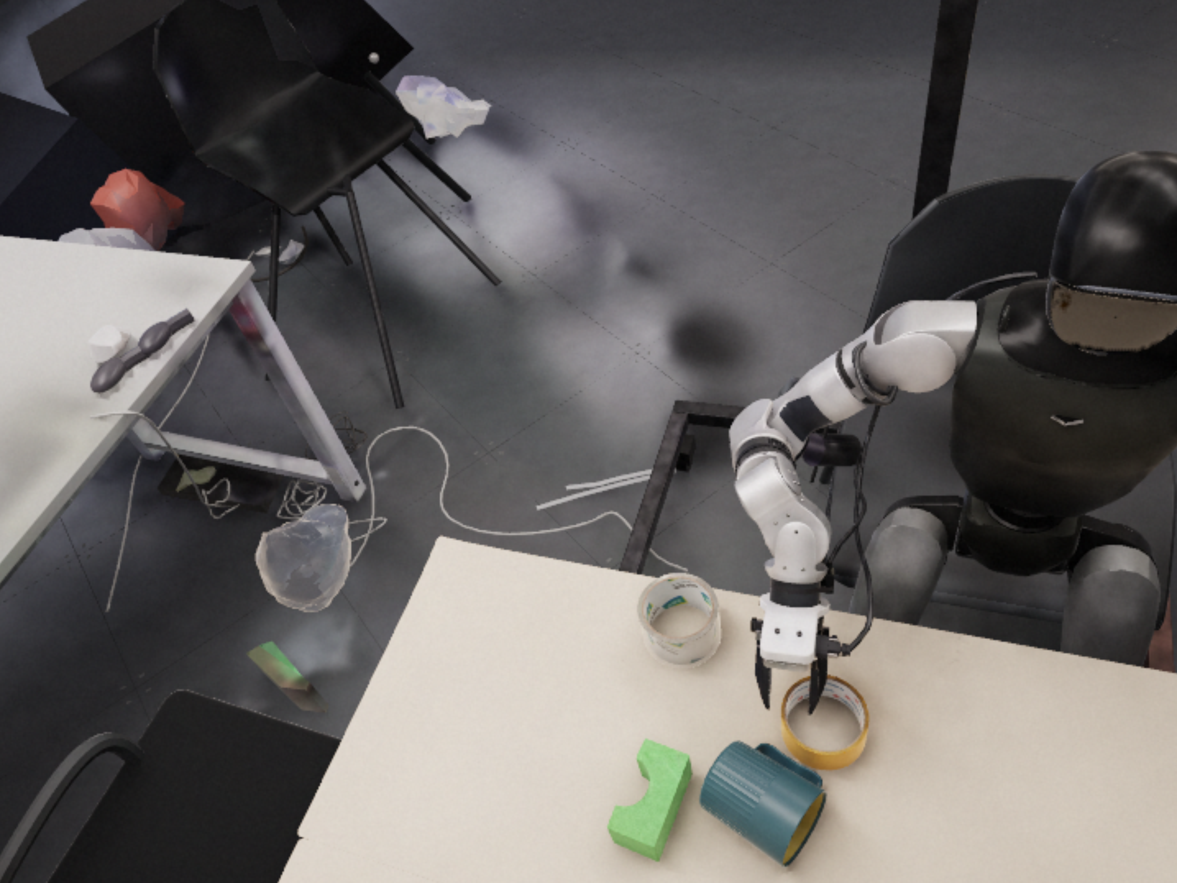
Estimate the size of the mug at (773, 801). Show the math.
Physical size ≈ 12.4 cm
Opposite edges: (715, 758), (813, 830)
Size in the image = sqrt((813 - 715)^2 + (830 - 758)^2) = 122 px
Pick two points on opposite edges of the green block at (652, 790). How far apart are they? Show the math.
Physical size ≈ 10.6 cm
Opposite edges: (630, 850), (669, 748)
Size in the image = sqrt((669 - 630)^2 + (850 - 748)^2) = 109 px
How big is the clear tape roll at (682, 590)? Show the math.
Physical size ≈ 10.6 cm
Opposite edges: (678, 573), (678, 667)
Size in the image = 667 - 573 = 94 px
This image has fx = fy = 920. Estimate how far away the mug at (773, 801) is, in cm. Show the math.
Distance from the camera = focal length * physical size / size in the image = 920 * 12.4 / 122 = 93.5 cm
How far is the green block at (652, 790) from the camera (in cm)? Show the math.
Distance from the camera = focal length * physical size / size in the image = 920 * 10.6 / 109 = 89.5 cm
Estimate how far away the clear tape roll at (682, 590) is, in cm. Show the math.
Distance from the camera = focal length * physical size / size in the image = 920 * 10.6 / 94 = 103.7 cm
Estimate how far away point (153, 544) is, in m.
2.396
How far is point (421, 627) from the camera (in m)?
1.144
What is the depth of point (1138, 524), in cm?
141.7
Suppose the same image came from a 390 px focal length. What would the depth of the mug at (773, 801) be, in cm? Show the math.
Distance from the camera = focal length * physical size / size in the image = 390 * 12.4 / 122 = 39.6 cm
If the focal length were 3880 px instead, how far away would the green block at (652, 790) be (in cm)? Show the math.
Distance from the camera = focal length * physical size / size in the image = 3880 * 10.6 / 109 = 377.3 cm
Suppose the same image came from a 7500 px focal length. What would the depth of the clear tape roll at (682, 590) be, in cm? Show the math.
Distance from the camera = focal length * physical size / size in the image = 7500 * 10.6 / 94 = 845.7 cm
